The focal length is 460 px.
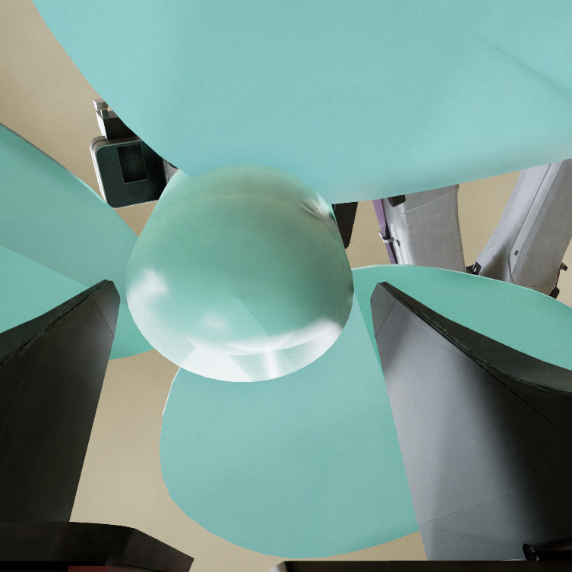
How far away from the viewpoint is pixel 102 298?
0.135m

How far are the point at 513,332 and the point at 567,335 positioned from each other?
0.084 feet

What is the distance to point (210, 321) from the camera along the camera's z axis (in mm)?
151

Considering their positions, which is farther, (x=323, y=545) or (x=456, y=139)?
(x=323, y=545)

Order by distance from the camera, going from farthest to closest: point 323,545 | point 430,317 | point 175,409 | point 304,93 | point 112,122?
point 112,122 → point 323,545 → point 175,409 → point 304,93 → point 430,317

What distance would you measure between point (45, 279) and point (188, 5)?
0.382 feet

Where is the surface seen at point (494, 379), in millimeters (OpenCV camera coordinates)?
(38, 17, 86)

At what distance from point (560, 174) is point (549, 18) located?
29.1 centimetres

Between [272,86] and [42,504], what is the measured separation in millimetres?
126

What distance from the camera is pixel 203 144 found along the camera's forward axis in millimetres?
141

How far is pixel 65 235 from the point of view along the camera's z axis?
166 millimetres

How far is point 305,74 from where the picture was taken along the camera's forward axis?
0.447 ft

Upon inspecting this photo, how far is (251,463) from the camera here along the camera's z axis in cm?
21.1

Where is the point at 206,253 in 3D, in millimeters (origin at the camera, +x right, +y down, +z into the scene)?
(-24, -10, 137)

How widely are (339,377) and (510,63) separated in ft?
0.426

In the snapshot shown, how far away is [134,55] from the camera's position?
0.122 metres

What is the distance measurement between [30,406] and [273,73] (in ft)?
0.359

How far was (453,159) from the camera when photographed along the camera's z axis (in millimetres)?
159

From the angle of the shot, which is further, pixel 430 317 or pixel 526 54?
pixel 526 54

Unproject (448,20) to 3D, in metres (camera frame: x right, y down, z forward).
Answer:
(0.047, -0.077, 0.135)

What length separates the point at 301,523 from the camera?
0.743 ft

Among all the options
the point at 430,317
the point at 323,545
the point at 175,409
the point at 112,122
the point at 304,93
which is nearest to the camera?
the point at 430,317
